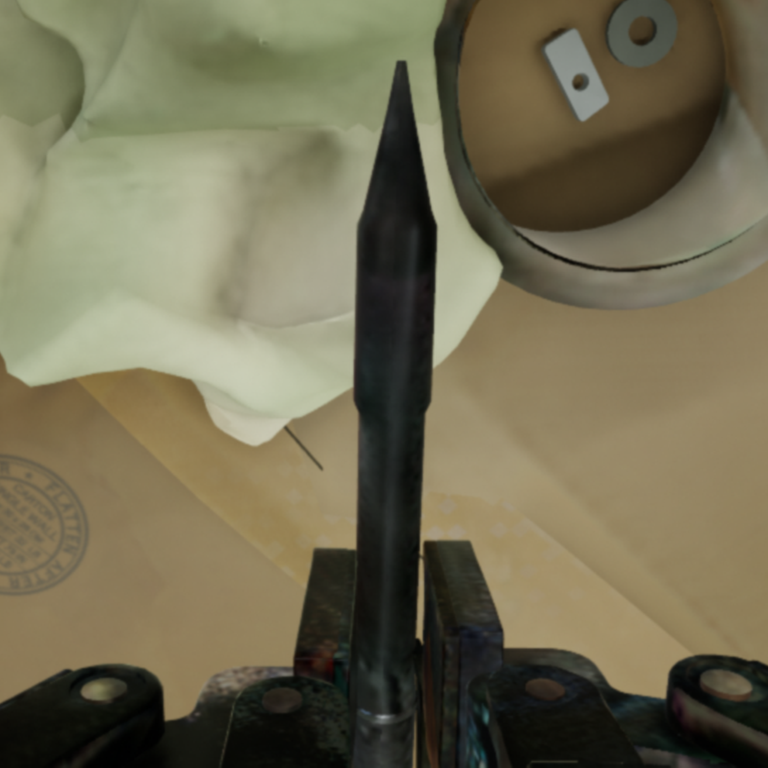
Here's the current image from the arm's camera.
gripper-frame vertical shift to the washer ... up: 96 mm
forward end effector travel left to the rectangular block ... 124 mm
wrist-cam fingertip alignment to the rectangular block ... right: 54 mm, up: 95 mm
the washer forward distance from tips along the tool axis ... 125 mm
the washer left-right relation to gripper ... right
